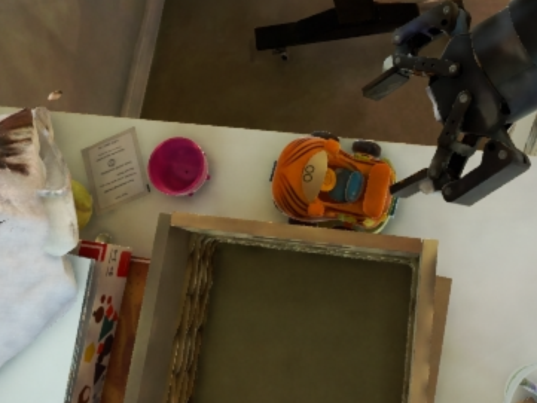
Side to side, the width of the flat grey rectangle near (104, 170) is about 6.4 centimeters.
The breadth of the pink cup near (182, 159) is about 5.9 centimeters.
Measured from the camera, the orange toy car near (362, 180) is 51.6 centimeters away.
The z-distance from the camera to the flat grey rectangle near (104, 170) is 61.3 centimeters.
